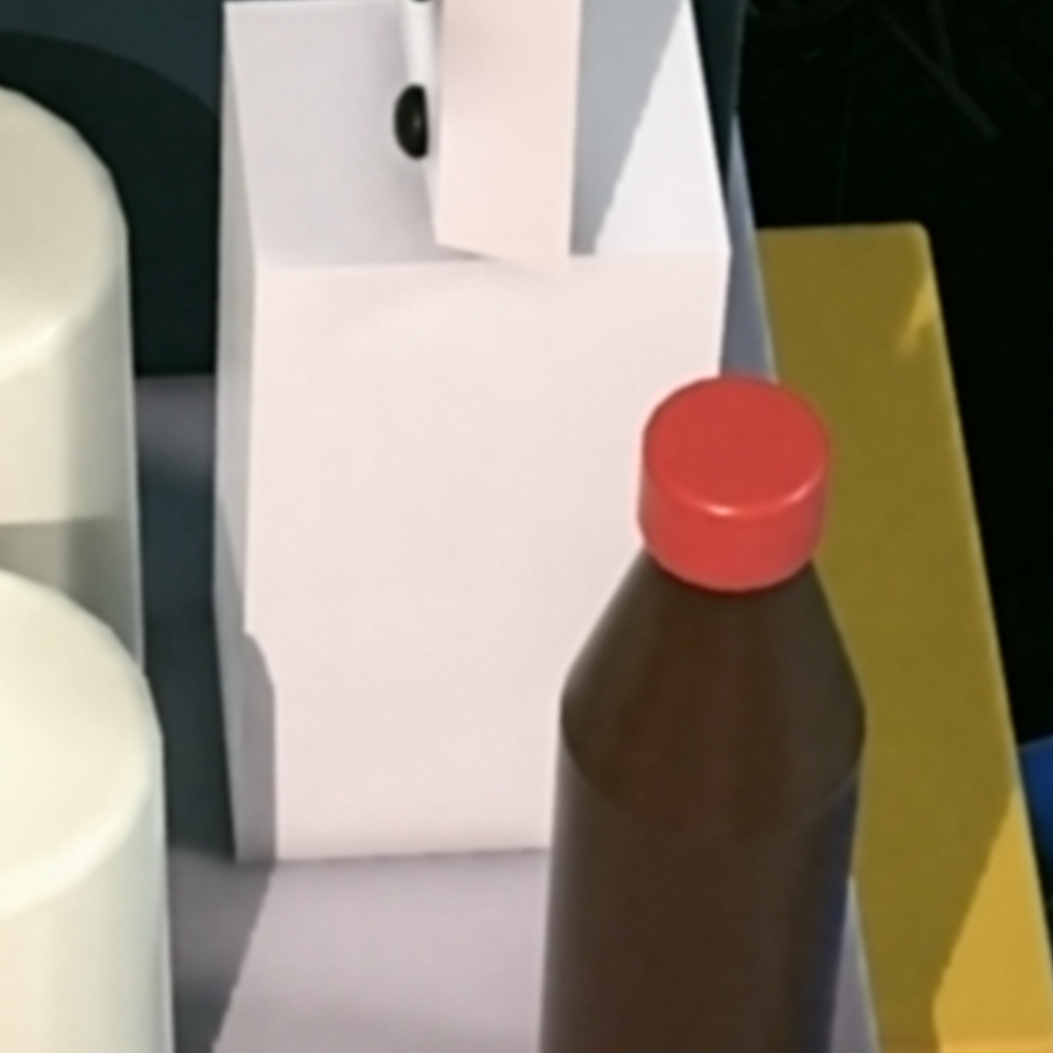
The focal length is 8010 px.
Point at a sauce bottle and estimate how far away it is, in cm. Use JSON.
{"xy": [707, 930], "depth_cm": 156.2}
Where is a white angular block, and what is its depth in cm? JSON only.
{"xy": [551, 136], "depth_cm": 155.3}
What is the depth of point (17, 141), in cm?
165.8
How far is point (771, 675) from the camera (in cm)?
152.3
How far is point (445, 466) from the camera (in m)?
1.643
